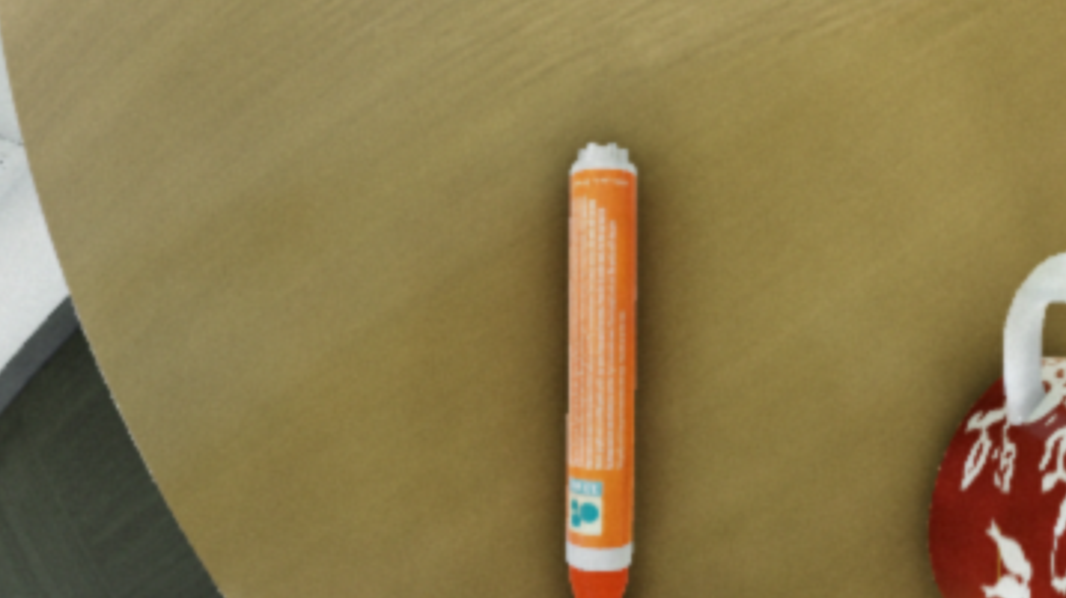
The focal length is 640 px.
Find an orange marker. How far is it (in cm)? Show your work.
Location: (591, 483)
Edge pixels: (599, 570), (604, 145)
Span in pixels = sqrt((604 - 599)**2 + (570 - 145)**2) = 425 px
Physical span ~ 10.3 cm
Depth = focal length * physical span / span in pixels = 640 * 10.3 / 425 = 15.5 cm
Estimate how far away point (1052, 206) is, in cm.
16.4
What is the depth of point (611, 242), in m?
0.149
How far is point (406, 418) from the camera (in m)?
0.166
